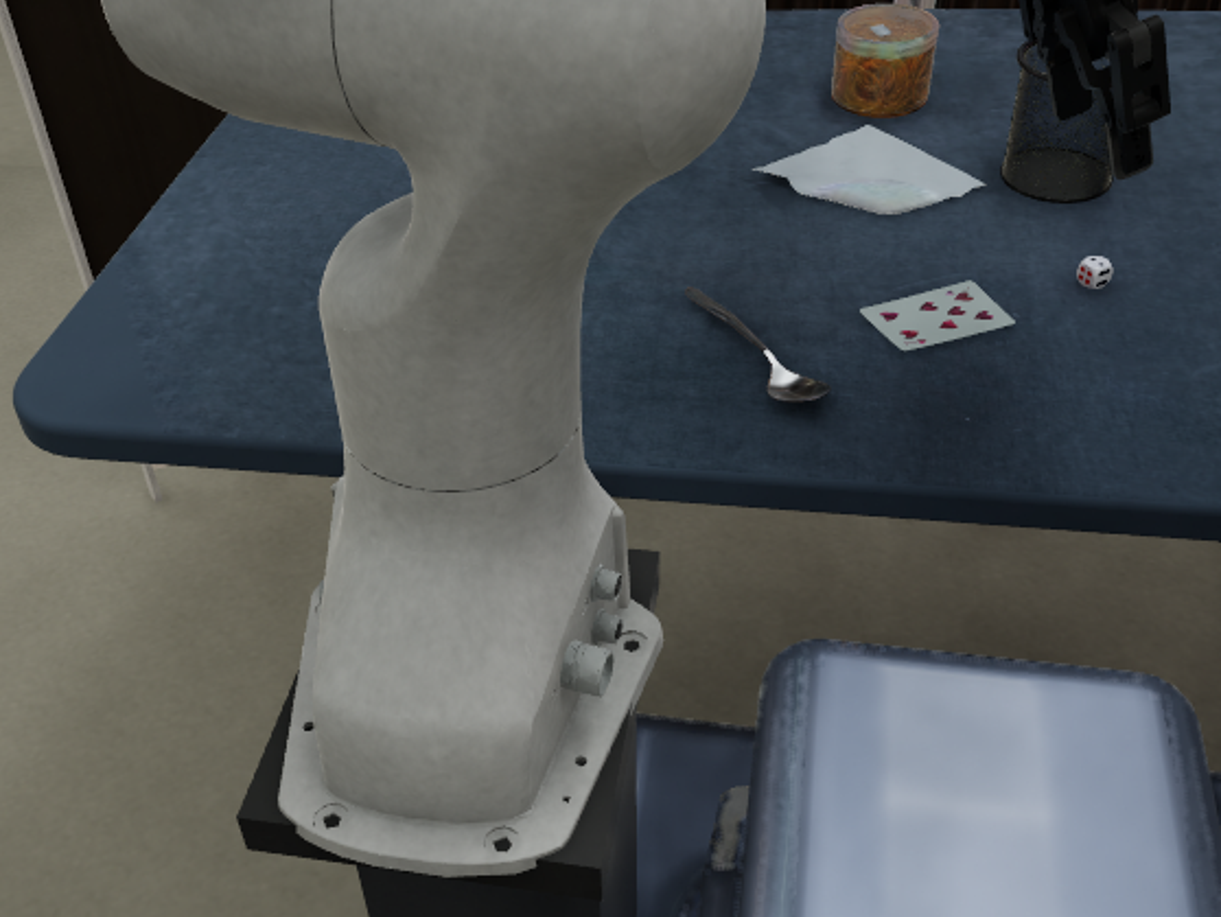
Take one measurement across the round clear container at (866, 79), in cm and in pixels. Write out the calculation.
Physical size ≈ 7.9 cm
Edge pixels: (832, 79), (929, 81)
Size in the image = √((929 − 832)² + (81 − 79)²) = 97 px
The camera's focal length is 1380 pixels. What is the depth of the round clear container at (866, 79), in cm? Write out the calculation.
Distance from the camera = focal length × physical size ÷ size in the image = 1380 × 7.9 ÷ 97 = 112.4 cm
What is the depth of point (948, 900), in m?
0.577
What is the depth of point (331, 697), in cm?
61.1
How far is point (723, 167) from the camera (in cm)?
110.4
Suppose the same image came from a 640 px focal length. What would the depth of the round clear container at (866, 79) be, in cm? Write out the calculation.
Distance from the camera = focal length × physical size ÷ size in the image = 640 × 7.9 ÷ 97 = 52.1 cm
